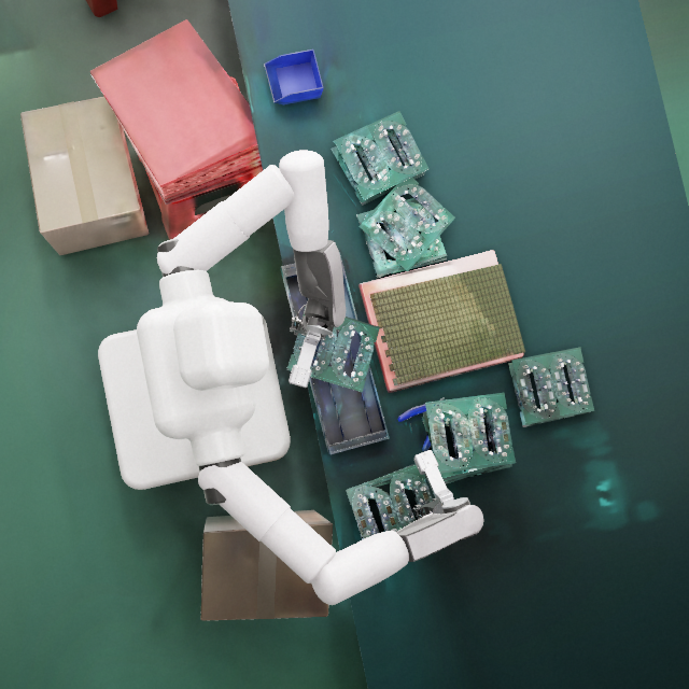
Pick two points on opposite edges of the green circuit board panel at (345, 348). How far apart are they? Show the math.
Physical span ≈ 17.2 cm
Endpoints: (335, 384), (354, 318)
Apparent span = √((354 − 335)² + (384 − 318)²) = 69 px
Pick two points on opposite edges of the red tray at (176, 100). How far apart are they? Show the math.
Physical span ≈ 41.2 cm
Endpoints: (141, 43), (216, 164)
Apparent span = √((216 − 141)² + (164 − 43)²) = 142 px
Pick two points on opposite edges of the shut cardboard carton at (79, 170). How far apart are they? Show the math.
Physical span ≈ 46.8 cm
Endpoints: (63, 103), (97, 246)
Apparent span = √((97 − 63)² + (246 − 103)²) = 147 px
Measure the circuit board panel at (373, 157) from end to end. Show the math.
Physical span ≈ 19.1 cm
Endpoints: (349, 170), (413, 138)
Apparent span = √((413 − 349)² + (170 − 138)²) = 72 px
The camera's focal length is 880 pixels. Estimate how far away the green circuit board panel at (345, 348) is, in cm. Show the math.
Distance = focal length × physical span / apparent span = 880 × 17.2 / 69 = 219.4 cm
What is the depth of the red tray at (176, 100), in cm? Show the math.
Distance = focal length × physical span / apparent span = 880 × 41.2 / 142 = 255.3 cm
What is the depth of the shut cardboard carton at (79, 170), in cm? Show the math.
Distance = focal length × physical span / apparent span = 880 × 46.8 / 147 = 280.2 cm
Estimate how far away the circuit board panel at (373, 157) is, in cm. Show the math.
Distance = focal length × physical span / apparent span = 880 × 19.1 / 72 = 233.4 cm
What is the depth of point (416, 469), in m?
2.127
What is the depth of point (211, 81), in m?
2.530
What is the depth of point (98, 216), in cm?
262.1
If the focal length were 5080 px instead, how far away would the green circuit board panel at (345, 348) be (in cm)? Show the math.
Distance = focal length × physical span / apparent span = 5080 × 17.2 / 69 = 1266.3 cm
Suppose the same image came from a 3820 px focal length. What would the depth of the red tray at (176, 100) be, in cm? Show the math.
Distance = focal length × physical span / apparent span = 3820 × 41.2 / 142 = 1108.3 cm
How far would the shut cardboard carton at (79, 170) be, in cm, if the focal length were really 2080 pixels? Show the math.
Distance = focal length × physical span / apparent span = 2080 × 46.8 / 147 = 662.2 cm
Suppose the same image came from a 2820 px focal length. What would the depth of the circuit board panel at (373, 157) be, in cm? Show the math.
Distance = focal length × physical span / apparent span = 2820 × 19.1 / 72 = 748.1 cm
